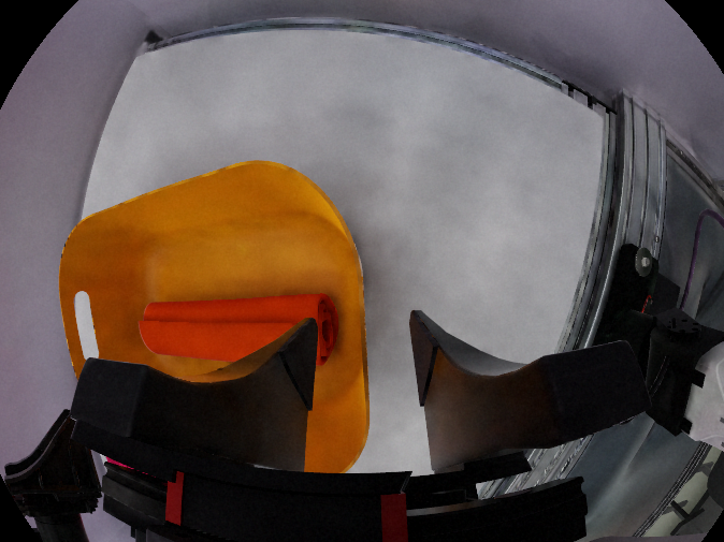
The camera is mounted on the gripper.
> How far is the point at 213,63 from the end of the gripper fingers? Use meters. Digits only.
0.376
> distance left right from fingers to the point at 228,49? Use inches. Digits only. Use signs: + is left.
6.7
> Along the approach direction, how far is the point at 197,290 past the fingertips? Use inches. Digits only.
3.8
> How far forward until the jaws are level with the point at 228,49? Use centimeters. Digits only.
31.7
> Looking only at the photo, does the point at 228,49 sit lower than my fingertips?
no
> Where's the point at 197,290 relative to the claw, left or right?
left
